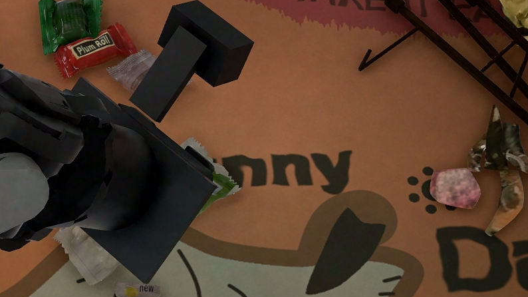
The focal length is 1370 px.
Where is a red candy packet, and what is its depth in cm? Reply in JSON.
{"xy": [105, 42], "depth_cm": 106.4}
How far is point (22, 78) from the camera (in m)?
0.62
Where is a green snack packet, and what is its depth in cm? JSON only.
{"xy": [83, 20], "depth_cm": 107.3}
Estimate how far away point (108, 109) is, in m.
0.75
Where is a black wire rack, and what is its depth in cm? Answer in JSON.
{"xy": [394, 0], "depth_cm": 109.8}
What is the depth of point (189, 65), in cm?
71.2
